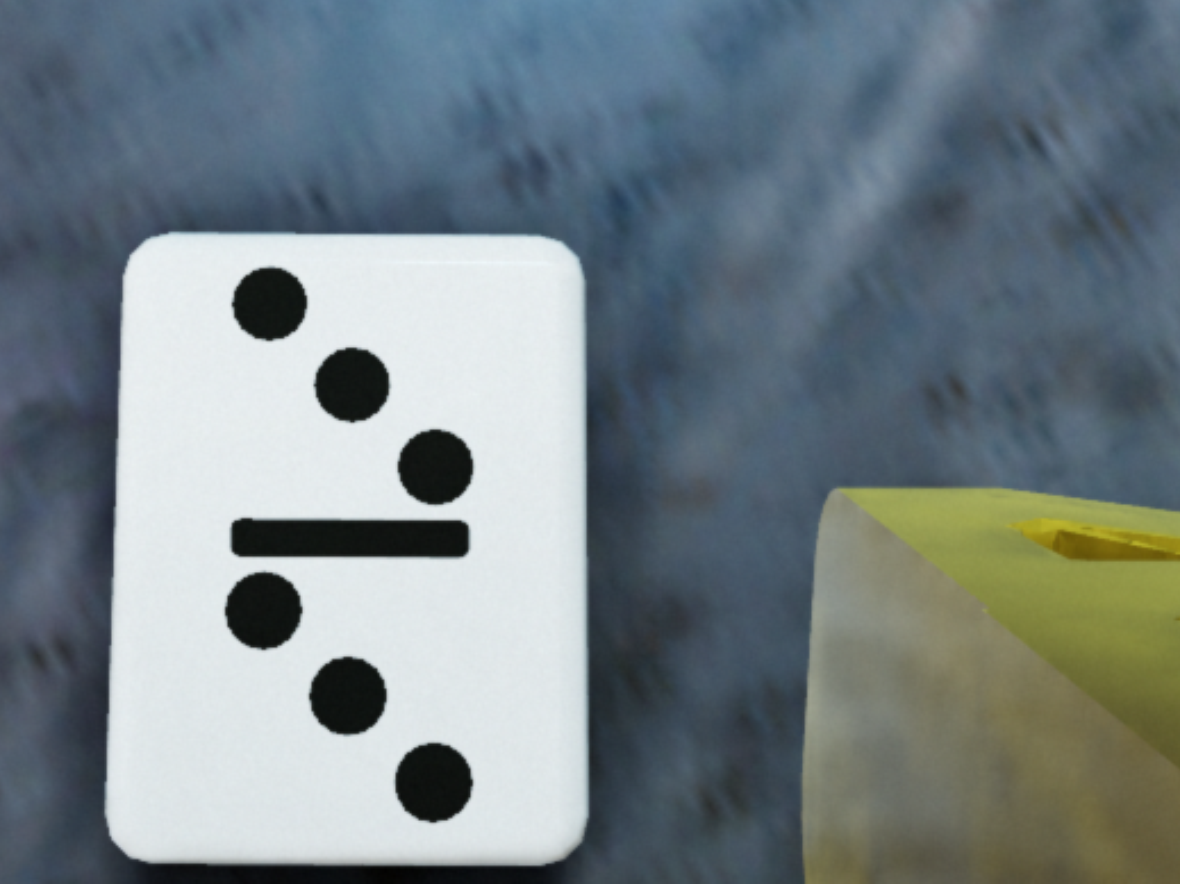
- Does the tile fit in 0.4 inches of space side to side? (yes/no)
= no
